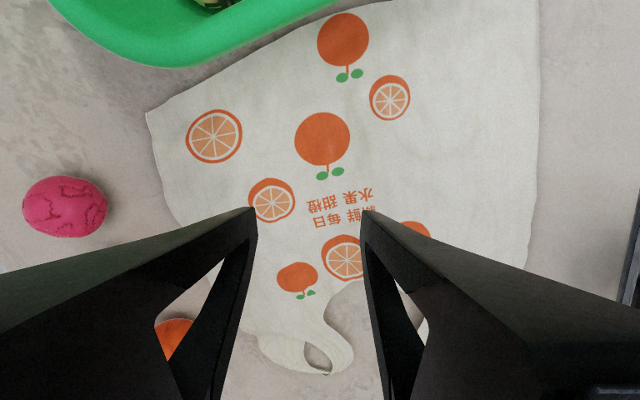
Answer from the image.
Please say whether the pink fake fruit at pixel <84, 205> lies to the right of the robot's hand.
Nope
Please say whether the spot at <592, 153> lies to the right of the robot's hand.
Yep
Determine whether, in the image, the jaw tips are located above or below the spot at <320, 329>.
Above
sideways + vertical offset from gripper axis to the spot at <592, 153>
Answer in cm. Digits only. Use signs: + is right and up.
(24.5, -2.6)
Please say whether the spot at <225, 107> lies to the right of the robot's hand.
Nope
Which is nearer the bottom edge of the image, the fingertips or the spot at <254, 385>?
The spot at <254, 385>
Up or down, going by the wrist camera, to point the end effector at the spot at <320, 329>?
down
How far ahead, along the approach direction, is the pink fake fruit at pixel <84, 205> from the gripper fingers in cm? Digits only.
15.0
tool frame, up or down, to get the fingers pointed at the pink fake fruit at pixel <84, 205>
down
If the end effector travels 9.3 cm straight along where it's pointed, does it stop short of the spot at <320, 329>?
Yep
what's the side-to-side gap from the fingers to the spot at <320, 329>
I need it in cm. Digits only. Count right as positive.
0.4
